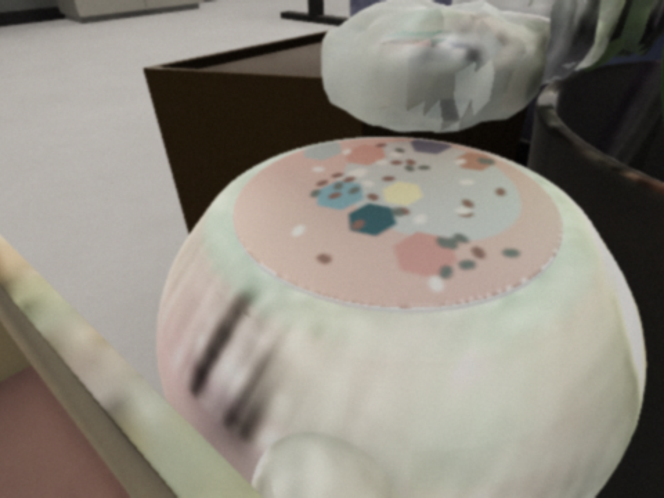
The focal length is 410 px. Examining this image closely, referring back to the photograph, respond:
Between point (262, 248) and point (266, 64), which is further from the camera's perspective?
point (266, 64)

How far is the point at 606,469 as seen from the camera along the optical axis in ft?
0.332

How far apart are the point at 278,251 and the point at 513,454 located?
7.1cm

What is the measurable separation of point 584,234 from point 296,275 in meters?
0.082

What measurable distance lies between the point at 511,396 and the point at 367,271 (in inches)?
1.63

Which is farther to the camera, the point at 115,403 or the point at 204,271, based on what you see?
the point at 204,271

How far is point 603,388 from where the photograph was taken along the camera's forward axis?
98mm

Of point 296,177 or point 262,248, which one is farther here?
point 296,177

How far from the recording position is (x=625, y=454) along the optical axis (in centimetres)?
22.4

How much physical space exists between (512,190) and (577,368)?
0.198 ft

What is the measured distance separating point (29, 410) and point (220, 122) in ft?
0.706

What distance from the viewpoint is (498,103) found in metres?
0.168

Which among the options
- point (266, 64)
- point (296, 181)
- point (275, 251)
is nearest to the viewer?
point (275, 251)

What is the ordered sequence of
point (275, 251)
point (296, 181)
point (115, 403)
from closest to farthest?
point (115, 403), point (275, 251), point (296, 181)

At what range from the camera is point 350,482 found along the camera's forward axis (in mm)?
80

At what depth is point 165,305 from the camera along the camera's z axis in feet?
0.421

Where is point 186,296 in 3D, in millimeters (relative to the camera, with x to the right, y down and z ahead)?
(-42, 14, 117)

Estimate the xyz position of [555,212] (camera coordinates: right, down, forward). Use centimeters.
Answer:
(6.5, -1.1, 12.3)

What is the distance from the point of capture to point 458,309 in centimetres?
9.5

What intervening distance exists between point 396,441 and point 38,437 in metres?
0.211

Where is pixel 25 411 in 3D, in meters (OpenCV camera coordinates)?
(-0.166, 0.088, 0.220)

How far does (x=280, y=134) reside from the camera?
292mm

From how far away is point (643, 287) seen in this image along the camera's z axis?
0.577 ft
